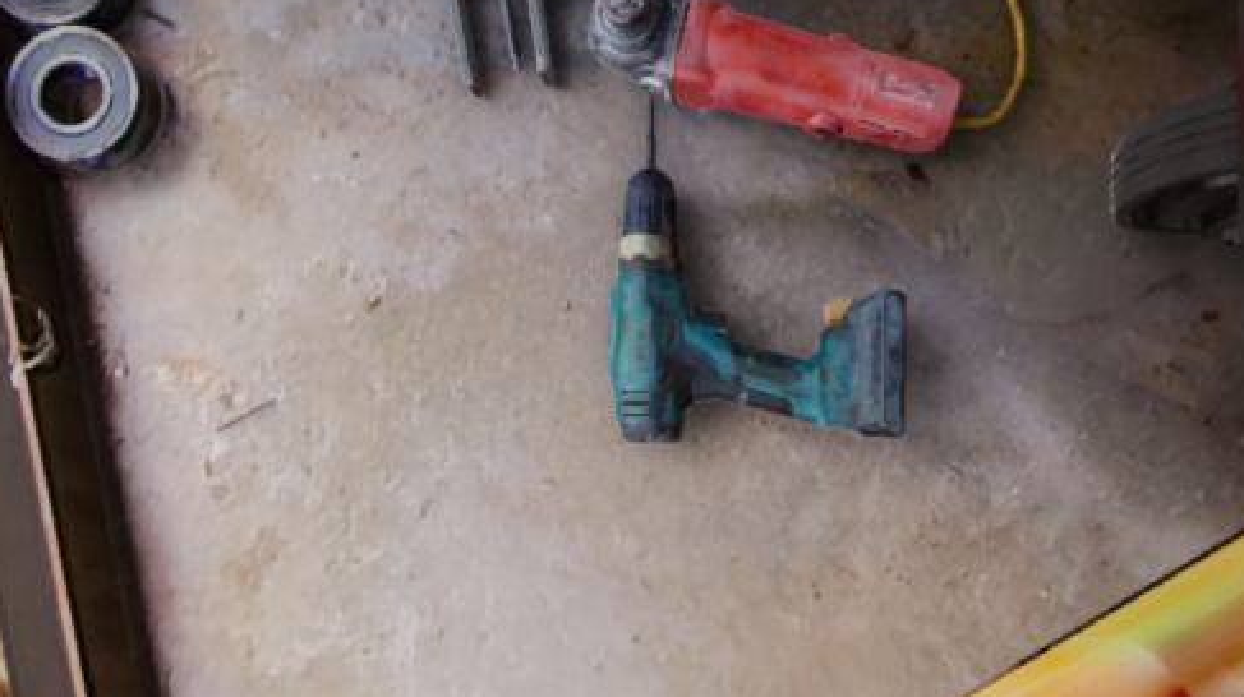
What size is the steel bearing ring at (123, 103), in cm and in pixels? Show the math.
True size ≈ 9.7 cm
Edge pixels: (46, 155), (120, 43)
Size in the image = sqrt((120 - 46)^2 + (155 - 43)^2) = 134 px
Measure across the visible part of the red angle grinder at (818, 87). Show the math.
True size ≈ 25.1 cm
Edge pixels: (590, 17), (949, 127)
Size in the image = sqrt((949 - 590)^2 + (127 - 17)^2) = 375 px
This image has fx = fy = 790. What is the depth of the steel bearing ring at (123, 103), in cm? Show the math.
Distance from the camera = focal length * true size / size in the image = 790 * 9.7 / 134 = 57.2 cm
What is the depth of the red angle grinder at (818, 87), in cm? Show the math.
Distance from the camera = focal length * true size / size in the image = 790 * 25.1 / 375 = 52.9 cm
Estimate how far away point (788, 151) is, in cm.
58.8
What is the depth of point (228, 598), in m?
0.587
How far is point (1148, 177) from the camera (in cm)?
47.7
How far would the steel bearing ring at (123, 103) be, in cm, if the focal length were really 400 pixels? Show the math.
Distance from the camera = focal length * true size / size in the image = 400 * 9.7 / 134 = 29.0 cm
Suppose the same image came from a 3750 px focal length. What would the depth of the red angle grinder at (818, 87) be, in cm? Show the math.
Distance from the camera = focal length * true size / size in the image = 3750 * 25.1 / 375 = 251.0 cm
